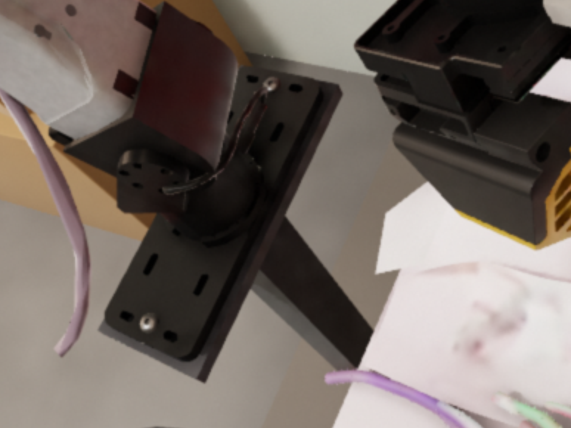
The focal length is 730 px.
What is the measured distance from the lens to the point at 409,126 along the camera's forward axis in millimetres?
252

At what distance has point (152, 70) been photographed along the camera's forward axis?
329 mm

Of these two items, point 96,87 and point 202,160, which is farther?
point 202,160

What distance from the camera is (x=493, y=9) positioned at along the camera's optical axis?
206mm

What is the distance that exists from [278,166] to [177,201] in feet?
0.334

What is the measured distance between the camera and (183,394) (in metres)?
1.258

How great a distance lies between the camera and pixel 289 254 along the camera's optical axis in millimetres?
535

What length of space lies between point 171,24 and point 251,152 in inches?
5.66

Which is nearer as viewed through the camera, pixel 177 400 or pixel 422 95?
pixel 422 95

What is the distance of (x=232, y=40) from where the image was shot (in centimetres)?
141.1

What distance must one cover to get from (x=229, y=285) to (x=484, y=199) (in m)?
0.234

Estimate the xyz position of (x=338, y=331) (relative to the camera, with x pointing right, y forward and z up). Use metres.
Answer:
(0.046, 0.660, -0.103)

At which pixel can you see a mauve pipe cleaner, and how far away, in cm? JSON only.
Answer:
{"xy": [356, 377], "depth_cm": 40.4}

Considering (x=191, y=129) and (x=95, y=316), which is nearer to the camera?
(x=191, y=129)

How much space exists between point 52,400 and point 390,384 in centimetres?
108.7

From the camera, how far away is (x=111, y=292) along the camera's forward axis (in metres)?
1.396

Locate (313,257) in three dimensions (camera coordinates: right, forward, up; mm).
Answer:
(21, 572, -33)

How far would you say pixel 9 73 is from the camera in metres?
0.314
